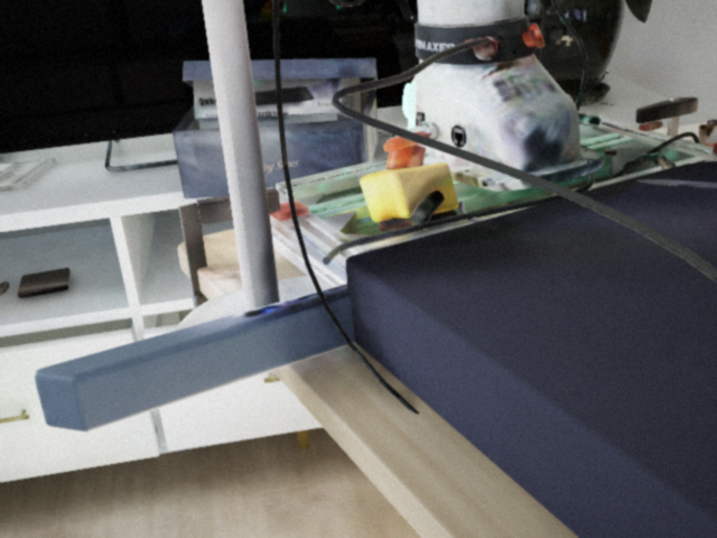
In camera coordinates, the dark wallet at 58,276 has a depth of 1.6 m.
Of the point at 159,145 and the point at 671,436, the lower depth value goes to the point at 671,436.
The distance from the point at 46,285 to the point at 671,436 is 1.4 m.
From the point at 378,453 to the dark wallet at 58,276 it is 1.2 m.
